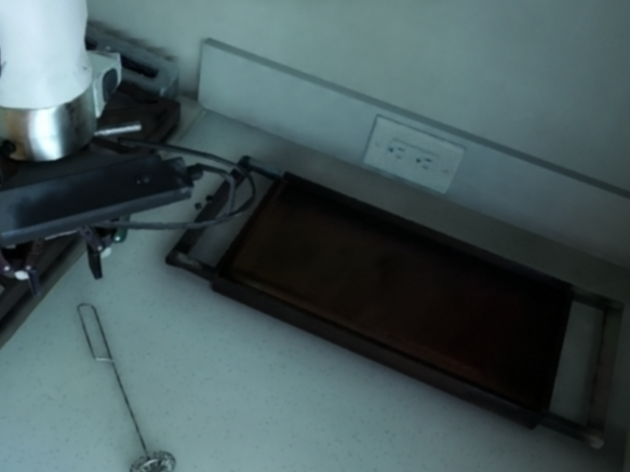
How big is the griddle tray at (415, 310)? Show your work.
Actual span ≈ 46.4 cm
Edges: (237, 233), (612, 380)
Apparent span = √((612 - 237)² + (380 - 233)²) = 403 px
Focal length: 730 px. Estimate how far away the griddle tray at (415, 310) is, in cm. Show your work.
Depth = focal length × actual span / apparent span = 730 × 46.4 / 403 = 84.0 cm
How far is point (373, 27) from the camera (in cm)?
91.6
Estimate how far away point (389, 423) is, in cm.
78.4
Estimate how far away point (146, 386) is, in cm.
77.7
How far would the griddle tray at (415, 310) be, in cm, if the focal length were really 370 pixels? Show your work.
Depth = focal length × actual span / apparent span = 370 × 46.4 / 403 = 42.6 cm
